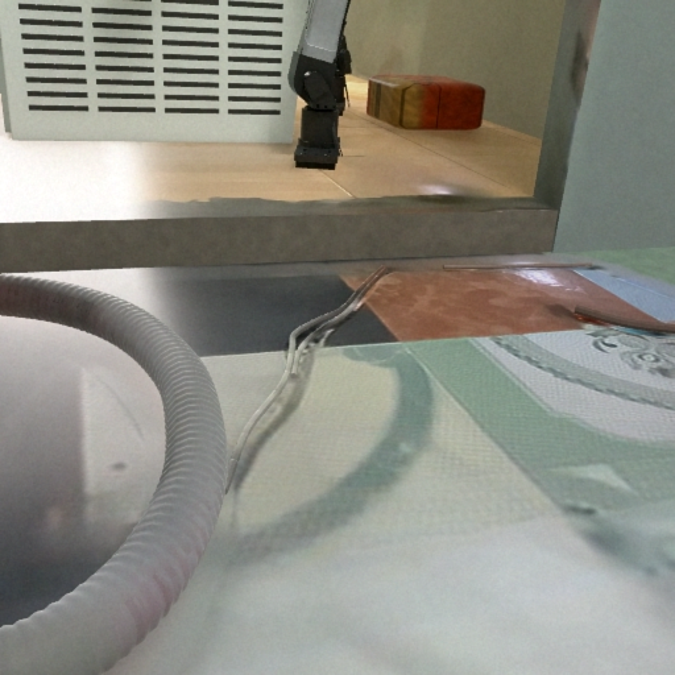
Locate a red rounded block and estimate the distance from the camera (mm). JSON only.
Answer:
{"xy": [384, 94], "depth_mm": 1638}

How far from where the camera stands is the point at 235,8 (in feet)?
4.242

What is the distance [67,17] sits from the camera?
1.230m

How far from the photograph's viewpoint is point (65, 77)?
1.264 metres

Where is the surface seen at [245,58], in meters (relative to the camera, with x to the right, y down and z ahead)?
(-0.159, -0.484, 1.328)

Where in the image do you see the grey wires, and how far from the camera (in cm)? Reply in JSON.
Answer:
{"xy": [292, 339], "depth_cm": 73.7}

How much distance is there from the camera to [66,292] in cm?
72.8

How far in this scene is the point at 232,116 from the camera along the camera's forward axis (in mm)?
1363

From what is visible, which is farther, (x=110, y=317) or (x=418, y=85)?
(x=418, y=85)

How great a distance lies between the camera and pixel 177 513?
0.428 m

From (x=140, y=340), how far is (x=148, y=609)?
31.2 cm

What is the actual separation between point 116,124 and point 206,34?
0.216 metres

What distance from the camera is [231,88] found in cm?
134.3

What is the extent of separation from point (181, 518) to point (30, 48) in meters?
1.068

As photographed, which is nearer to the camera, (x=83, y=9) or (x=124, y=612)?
(x=124, y=612)

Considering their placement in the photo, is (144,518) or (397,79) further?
(397,79)

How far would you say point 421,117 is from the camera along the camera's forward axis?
1596 mm

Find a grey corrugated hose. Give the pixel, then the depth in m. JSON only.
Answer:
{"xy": [82, 636], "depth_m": 0.349}

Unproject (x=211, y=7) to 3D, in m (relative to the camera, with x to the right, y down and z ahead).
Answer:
(-0.211, -0.553, 1.282)

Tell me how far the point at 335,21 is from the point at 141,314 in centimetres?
71.2
